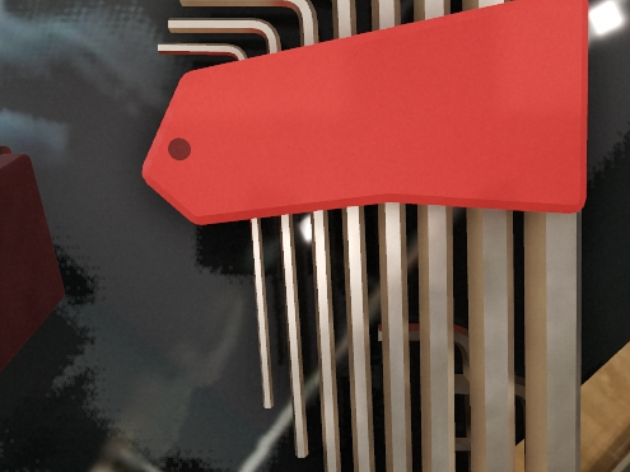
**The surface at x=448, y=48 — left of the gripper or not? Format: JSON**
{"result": false}

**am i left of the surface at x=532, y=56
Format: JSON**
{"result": true}

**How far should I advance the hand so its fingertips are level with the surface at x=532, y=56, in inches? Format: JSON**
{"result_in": 1.7}

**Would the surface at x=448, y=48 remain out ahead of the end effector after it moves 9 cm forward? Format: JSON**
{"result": false}

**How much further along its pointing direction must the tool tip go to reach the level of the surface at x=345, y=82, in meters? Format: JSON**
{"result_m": 0.042}

